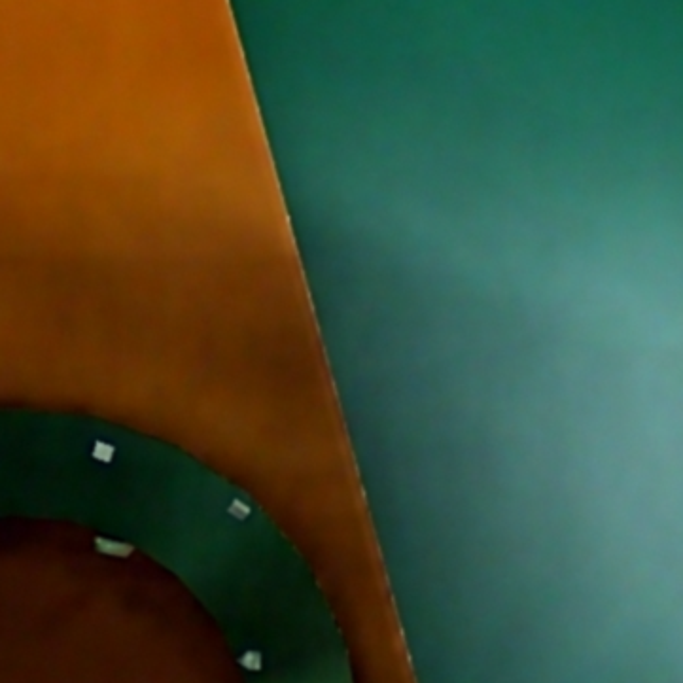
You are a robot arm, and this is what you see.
Q1. The surface at (420,265) — depth? Use centimeters. Digits only.
A1. 18.9

Q2. From the camera, how far is the surface at (89,277)? Use centimeters. Digits only.
A2. 12.4

Q3. I need the actual distance from the surface at (420,265) to the surface at (366,678), not the on-screen one. Use centimeters. Digits only.
A3. 7.6

Q4. How far does the surface at (231,48) lie from the point of view of this shot? Use centimeters. Digits only.
A4. 12.3

